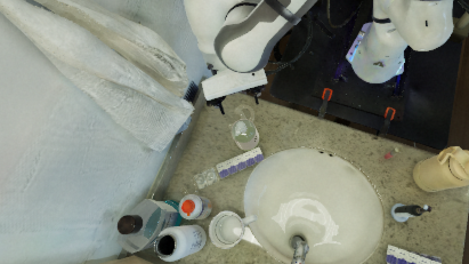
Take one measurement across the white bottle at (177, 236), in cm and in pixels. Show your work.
Real span ≈ 7.8 cm
Edge pixels: (173, 226), (186, 255)
Span in pixels = √((186 − 173)² + (255 − 226)²) = 32 px
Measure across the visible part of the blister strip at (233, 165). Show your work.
Real span ≈ 14.9 cm
Edge pixels: (217, 172), (262, 153)
Span in pixels = √((262 − 217)² + (172 − 153)²) = 49 px
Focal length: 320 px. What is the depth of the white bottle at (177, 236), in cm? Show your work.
Depth = focal length × real span ÷ span in pixels = 320 × 7.8 ÷ 32 = 78.0 cm
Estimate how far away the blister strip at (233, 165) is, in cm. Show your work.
Depth = focal length × real span ÷ span in pixels = 320 × 14.9 ÷ 49 = 97.3 cm
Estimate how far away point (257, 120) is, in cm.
106.9
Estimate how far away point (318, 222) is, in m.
1.08
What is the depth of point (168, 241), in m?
0.82
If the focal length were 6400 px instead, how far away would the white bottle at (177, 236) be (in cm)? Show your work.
Depth = focal length × real span ÷ span in pixels = 6400 × 7.8 ÷ 32 = 1560.0 cm
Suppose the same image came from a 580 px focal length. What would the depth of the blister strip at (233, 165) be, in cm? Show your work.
Depth = focal length × real span ÷ span in pixels = 580 × 14.9 ÷ 49 = 176.4 cm
